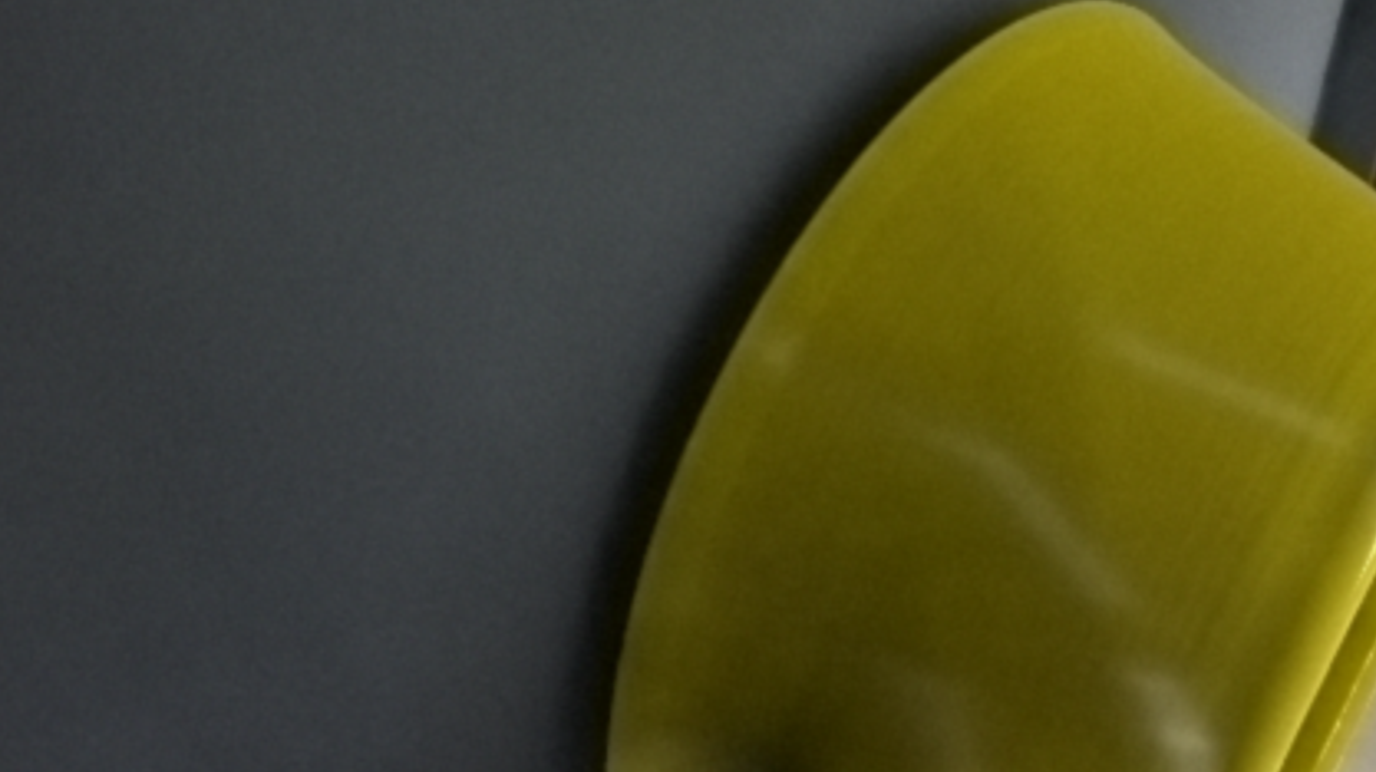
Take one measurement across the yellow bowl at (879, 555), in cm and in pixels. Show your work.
True size ≈ 7.9 cm
Opposite edges: (716, 378), (1369, 705)
Apparent size = √((1369 - 716)² + (705 - 378)²) = 730 px
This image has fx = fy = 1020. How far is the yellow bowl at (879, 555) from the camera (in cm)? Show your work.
Distance = focal length · true size / apparent size = 1020 · 7.9 / 730 = 11.0 cm
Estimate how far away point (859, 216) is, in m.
0.115
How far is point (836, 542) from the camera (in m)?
0.111
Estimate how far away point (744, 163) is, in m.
0.113
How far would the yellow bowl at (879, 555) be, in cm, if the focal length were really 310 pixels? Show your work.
Distance = focal length · true size / apparent size = 310 · 7.9 / 730 = 3.4 cm
